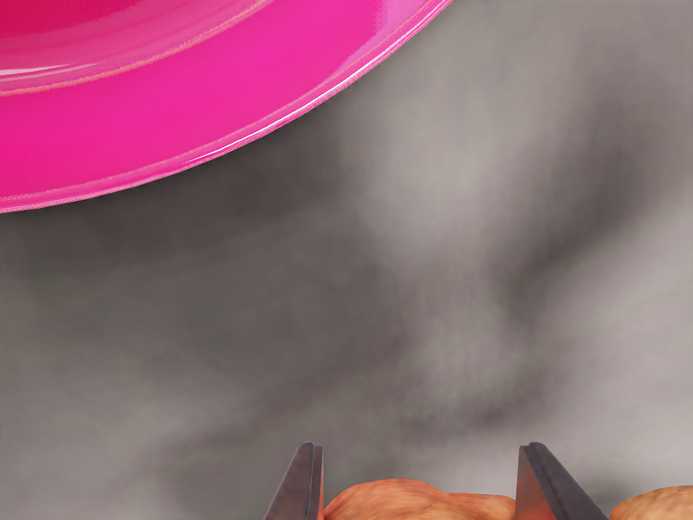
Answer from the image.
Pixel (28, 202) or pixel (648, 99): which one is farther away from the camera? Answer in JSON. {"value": "pixel (648, 99)"}
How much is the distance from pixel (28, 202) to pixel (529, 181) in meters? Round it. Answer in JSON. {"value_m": 0.08}
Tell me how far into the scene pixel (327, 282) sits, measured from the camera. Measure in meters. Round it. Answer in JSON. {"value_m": 0.14}
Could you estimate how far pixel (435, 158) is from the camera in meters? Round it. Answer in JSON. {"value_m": 0.13}
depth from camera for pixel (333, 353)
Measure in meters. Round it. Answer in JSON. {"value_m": 0.14}
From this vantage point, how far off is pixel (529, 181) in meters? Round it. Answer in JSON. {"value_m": 0.13}
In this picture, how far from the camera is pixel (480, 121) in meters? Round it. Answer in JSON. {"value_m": 0.13}
